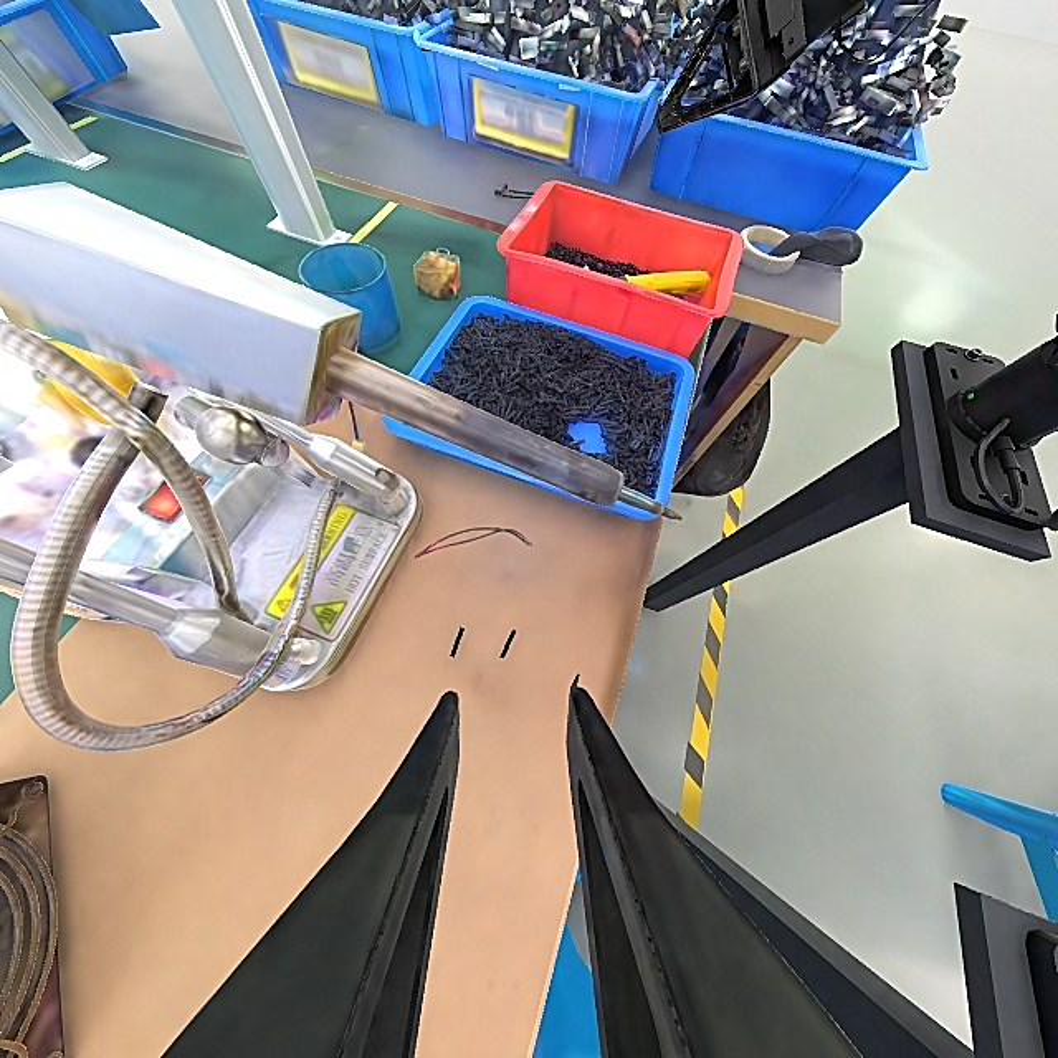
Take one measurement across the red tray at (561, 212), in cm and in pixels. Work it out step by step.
Actual size ≈ 20.0 cm
Edge pixels: (501, 235), (730, 300)
Size in the image = √((730 − 501)² + (300 − 235)²) = 238 px
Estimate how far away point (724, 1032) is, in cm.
3.4
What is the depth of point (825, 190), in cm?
39.7
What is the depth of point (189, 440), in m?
0.196
